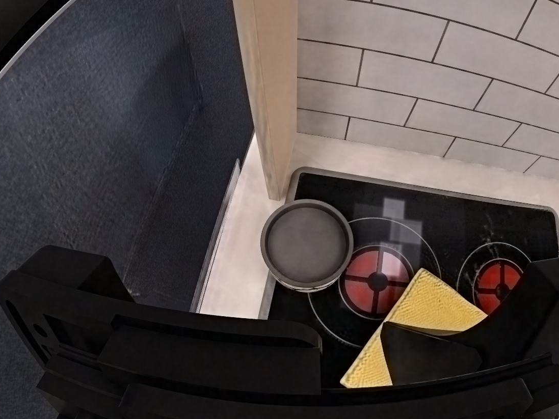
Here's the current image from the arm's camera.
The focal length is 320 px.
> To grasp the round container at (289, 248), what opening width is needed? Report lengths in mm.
To fit around the round container at (289, 248), the fingers should spread 65 mm.
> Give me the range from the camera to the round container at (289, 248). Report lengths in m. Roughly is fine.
The z-distance from the camera to the round container at (289, 248) is 0.22 m.
